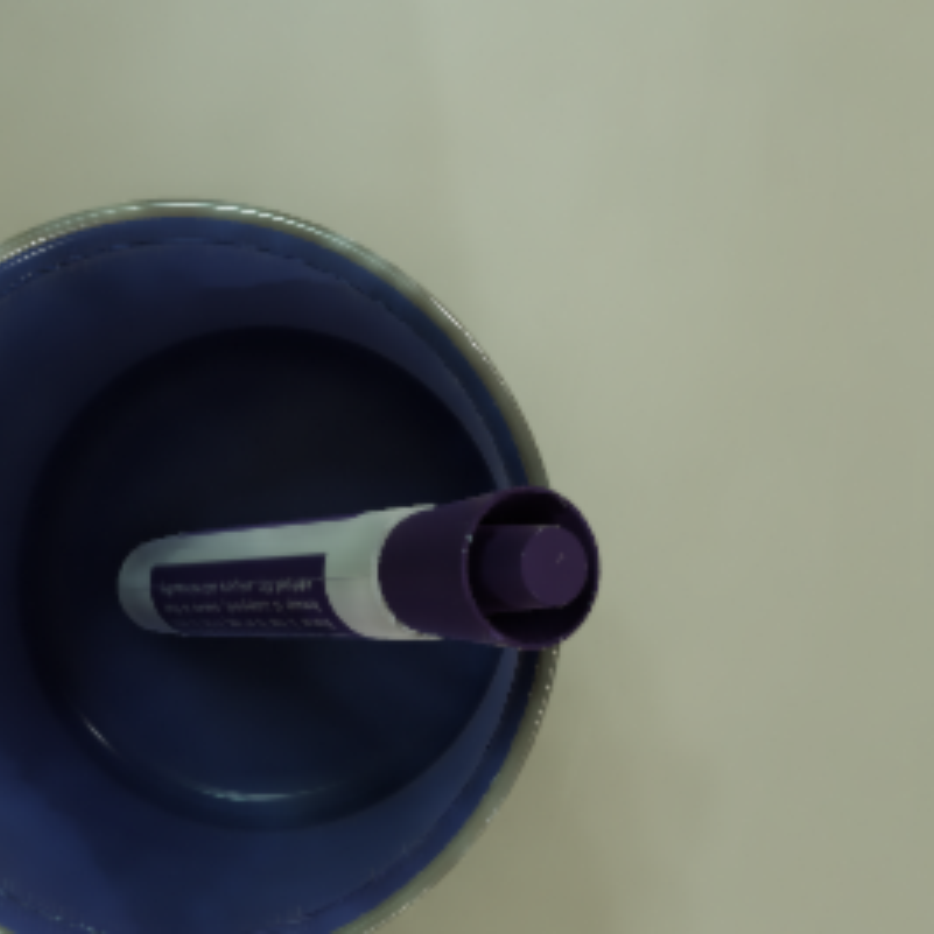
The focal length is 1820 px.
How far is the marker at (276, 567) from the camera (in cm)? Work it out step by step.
True span: about 1.6 cm
Opposite edges: (274, 521), (280, 636)
Span in the image = sqrt((280 - 274)^2 + (636 - 521)^2) = 115 px
Depth = focal length * true span / span in the image = 1820 * 1.6 / 115 = 25.3 cm
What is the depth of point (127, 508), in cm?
31.4
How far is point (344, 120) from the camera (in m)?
0.320
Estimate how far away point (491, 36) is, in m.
0.319
